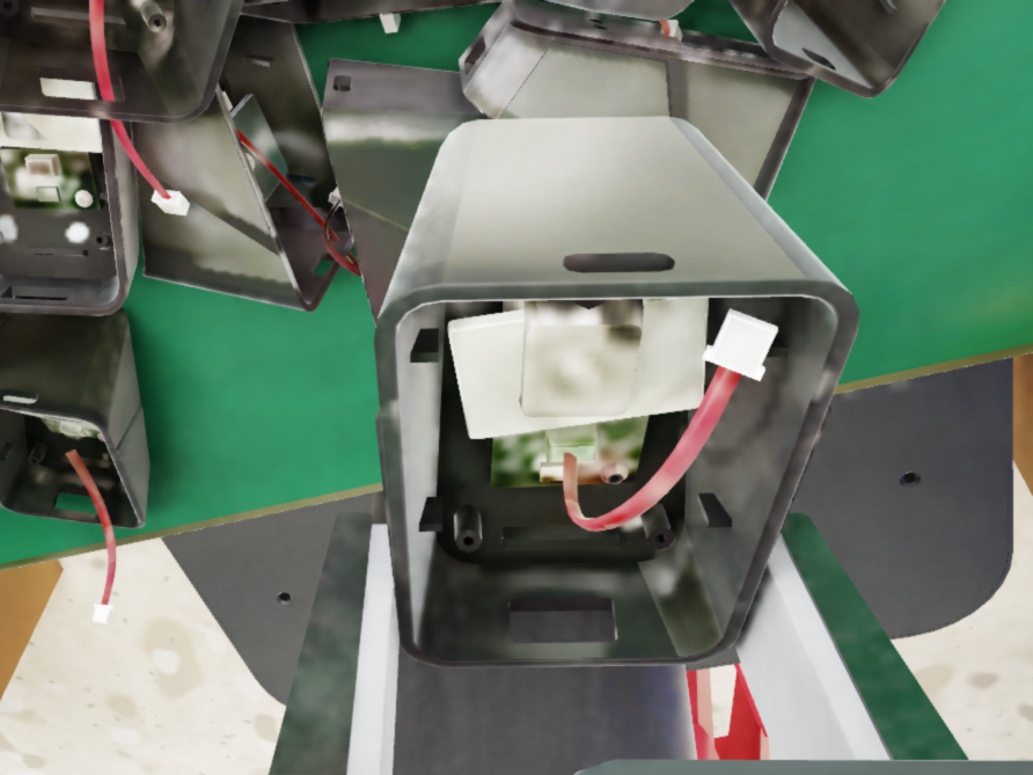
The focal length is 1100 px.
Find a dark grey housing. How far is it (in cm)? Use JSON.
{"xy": [628, 278], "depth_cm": 8.9}
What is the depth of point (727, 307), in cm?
11.8
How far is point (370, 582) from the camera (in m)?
0.12
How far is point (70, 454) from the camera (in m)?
0.29
